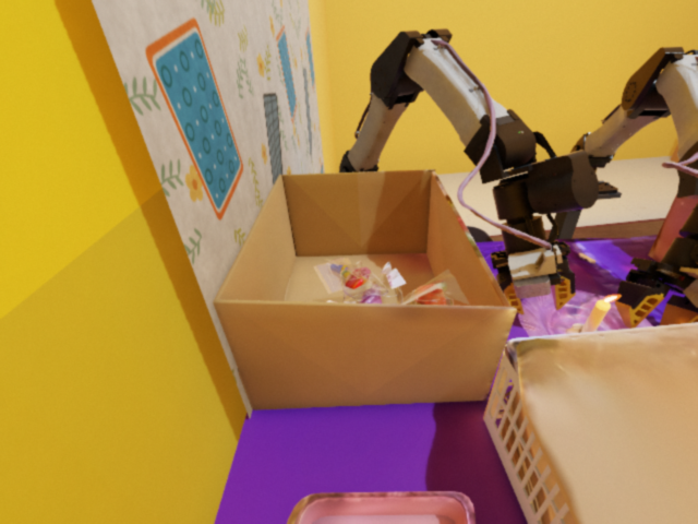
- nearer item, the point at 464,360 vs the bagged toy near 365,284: The point at 464,360.
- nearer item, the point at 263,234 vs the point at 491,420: The point at 491,420.
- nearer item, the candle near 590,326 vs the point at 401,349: The point at 401,349.
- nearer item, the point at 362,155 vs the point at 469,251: The point at 469,251.
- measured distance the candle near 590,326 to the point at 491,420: 9.2 inches.
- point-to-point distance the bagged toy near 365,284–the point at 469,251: 6.3 inches.
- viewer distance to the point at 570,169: 16.5 inches.
